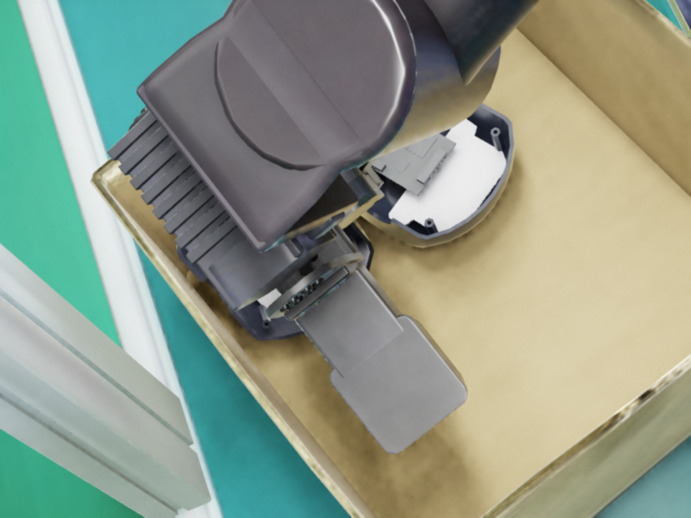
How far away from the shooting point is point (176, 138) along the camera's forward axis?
0.603 m

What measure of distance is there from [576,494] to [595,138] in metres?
0.246

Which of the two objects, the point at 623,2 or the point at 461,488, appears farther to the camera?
the point at 461,488

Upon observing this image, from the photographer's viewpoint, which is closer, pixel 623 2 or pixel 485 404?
pixel 623 2

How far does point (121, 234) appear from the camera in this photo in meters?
1.028

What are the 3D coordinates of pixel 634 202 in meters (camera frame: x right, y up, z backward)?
(0.169, 0.033, -0.957)

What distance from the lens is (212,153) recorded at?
0.596m

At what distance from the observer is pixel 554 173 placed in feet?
3.200

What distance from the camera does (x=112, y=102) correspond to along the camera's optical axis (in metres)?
1.070

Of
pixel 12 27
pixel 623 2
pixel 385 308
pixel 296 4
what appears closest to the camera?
pixel 296 4

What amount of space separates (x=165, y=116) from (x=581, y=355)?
0.399m

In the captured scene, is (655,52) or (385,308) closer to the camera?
(385,308)

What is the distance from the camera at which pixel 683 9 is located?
5.043 feet

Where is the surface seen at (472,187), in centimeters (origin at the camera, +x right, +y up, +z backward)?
(7.4, 4.2, -95.8)

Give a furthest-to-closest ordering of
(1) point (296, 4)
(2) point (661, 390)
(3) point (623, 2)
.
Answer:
(3) point (623, 2) > (2) point (661, 390) > (1) point (296, 4)

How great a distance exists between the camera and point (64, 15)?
1.103 metres

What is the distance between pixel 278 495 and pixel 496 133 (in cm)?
24.4

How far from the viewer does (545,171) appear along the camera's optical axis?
0.977 m

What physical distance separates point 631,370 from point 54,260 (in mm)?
372

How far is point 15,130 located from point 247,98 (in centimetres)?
53.7

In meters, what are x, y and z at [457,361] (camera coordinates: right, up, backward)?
(0.065, -0.059, -0.946)

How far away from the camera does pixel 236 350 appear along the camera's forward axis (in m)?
0.873

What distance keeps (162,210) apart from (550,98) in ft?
1.294
